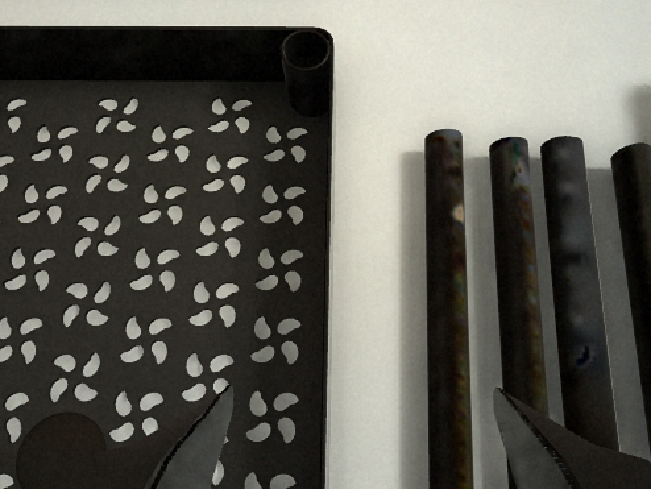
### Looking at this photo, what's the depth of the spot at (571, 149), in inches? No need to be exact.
Depth: 10 inches.

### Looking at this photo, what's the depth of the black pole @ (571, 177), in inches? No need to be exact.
Depth: 9 inches.

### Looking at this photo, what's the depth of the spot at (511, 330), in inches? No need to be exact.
Depth: 9 inches.

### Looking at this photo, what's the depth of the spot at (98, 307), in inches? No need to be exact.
Depth: 10 inches.

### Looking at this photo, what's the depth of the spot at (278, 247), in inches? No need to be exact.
Depth: 10 inches.

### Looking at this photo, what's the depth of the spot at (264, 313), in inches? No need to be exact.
Depth: 10 inches.

